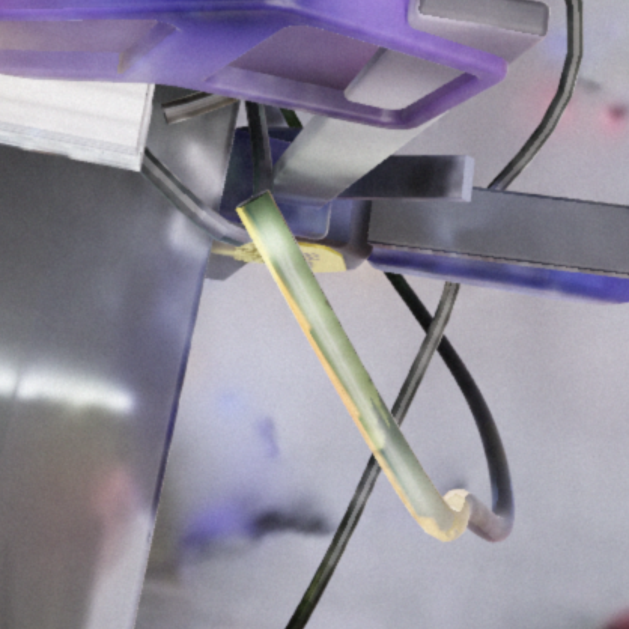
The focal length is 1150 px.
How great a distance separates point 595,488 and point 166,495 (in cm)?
39.7

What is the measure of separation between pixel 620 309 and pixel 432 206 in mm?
897

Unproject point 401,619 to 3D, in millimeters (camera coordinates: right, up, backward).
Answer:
(78, -273, -1046)

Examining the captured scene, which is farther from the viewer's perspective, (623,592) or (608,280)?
(623,592)

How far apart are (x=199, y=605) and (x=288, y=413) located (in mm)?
184

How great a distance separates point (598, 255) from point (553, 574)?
875 mm

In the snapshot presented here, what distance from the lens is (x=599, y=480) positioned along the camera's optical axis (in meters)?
1.082

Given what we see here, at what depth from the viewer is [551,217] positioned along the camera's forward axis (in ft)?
0.805

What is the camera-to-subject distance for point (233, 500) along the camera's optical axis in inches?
40.86

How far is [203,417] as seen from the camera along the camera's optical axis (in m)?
1.042

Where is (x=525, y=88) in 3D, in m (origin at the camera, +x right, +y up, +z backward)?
(0.207, 0.221, -1.112)

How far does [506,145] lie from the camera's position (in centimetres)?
110.4

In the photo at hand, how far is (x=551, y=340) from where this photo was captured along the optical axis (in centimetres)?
109.0

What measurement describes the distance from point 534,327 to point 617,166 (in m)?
0.183

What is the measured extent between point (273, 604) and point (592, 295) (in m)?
0.803

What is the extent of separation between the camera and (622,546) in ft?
3.538

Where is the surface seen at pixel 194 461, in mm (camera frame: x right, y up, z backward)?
(-106, -130, -1037)

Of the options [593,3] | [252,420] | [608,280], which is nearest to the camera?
[608,280]

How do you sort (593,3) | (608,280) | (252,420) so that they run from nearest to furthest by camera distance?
(608,280) → (252,420) → (593,3)

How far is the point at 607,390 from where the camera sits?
109.2 cm

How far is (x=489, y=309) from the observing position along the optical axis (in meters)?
1.085
